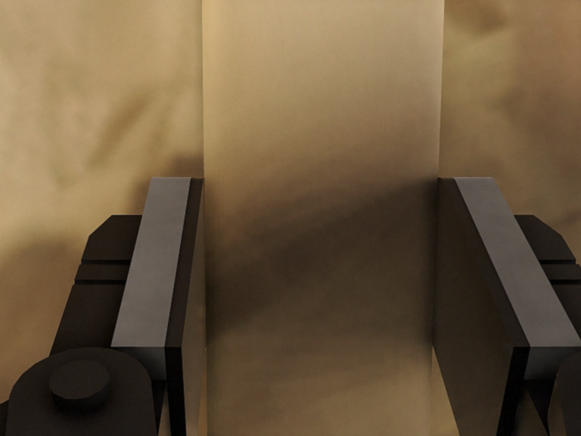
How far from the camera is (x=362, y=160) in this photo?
0.11 meters

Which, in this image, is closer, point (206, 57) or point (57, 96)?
point (206, 57)

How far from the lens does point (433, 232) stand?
0.11 m

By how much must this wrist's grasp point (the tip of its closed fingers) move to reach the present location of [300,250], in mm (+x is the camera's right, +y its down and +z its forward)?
(-3, -2, 1)

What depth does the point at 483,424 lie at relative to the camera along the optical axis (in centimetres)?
9.0

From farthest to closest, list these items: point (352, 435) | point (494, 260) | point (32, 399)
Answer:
point (352, 435)
point (494, 260)
point (32, 399)

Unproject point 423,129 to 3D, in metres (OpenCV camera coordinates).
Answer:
(0.017, -0.011, 0.110)

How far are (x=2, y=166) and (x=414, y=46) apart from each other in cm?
9.2

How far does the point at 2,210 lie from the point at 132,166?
0.03 meters

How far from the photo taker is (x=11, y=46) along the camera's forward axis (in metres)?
0.16

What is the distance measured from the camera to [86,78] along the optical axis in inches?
6.39

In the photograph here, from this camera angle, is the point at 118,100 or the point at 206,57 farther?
the point at 118,100

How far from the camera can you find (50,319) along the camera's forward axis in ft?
0.56

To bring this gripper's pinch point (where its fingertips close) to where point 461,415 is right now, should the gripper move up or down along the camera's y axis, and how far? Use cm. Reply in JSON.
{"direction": "down", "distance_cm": 1.7}

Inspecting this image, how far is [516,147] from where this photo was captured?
16.6cm

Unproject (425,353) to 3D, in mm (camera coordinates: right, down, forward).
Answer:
(18, 18, 115)

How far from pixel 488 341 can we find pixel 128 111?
0.318 ft

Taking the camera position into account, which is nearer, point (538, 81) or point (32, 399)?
point (32, 399)

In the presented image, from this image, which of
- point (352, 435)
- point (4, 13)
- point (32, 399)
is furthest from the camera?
point (4, 13)

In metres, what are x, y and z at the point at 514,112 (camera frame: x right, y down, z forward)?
(0.043, -0.020, 0.165)

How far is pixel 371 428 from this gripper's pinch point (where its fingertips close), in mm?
25

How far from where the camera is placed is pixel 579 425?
70 mm

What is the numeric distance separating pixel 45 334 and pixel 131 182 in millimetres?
36

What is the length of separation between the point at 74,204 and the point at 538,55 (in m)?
0.09

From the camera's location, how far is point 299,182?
0.364 feet

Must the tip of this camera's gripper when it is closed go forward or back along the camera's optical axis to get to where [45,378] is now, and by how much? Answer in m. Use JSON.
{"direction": "back", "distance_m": 0.038}

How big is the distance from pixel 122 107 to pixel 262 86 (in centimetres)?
6.2
